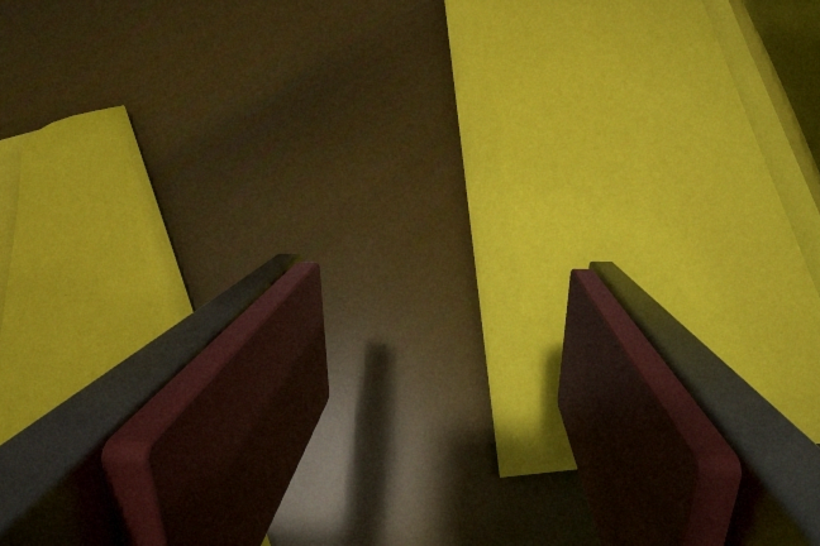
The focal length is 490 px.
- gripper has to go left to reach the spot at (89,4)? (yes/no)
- yes
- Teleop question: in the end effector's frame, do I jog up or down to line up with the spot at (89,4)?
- up
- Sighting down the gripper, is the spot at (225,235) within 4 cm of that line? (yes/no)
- no
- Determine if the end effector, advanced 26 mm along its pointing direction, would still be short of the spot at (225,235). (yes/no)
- yes
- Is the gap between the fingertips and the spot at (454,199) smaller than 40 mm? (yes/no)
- no
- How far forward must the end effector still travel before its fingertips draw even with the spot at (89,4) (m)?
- 0.106 m
